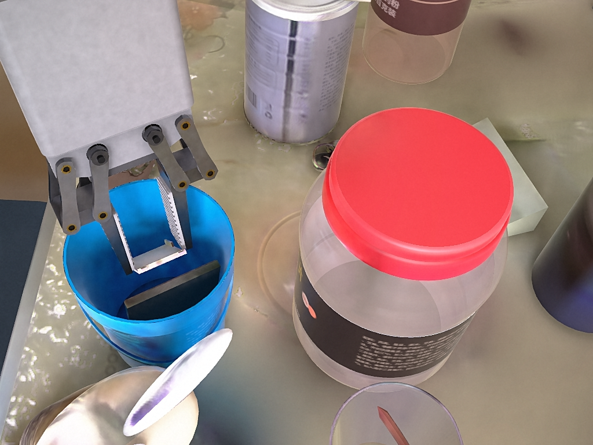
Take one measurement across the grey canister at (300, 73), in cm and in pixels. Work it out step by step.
True size ≈ 9.6 cm
Endpoints: (244, 72), (346, 74)
Size in the image = √((346 − 244)² + (74 − 72)²) = 102 px
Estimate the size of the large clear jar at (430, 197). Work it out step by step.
True size ≈ 11.5 cm
Endpoints: (326, 171), (510, 217)
Size in the image = √((510 − 326)² + (217 − 171)²) = 190 px
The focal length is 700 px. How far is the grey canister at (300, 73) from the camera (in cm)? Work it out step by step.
Distance = focal length × true size ÷ size in the image = 700 × 9.6 ÷ 102 = 65.9 cm
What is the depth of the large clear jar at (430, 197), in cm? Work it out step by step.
Distance = focal length × true size ÷ size in the image = 700 × 11.5 ÷ 190 = 42.4 cm
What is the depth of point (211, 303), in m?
0.468
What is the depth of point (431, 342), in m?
0.479
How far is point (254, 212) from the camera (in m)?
0.652
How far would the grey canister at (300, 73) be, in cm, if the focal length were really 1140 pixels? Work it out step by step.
Distance = focal length × true size ÷ size in the image = 1140 × 9.6 ÷ 102 = 107.3 cm
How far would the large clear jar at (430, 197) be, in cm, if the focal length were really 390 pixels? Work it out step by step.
Distance = focal length × true size ÷ size in the image = 390 × 11.5 ÷ 190 = 23.6 cm
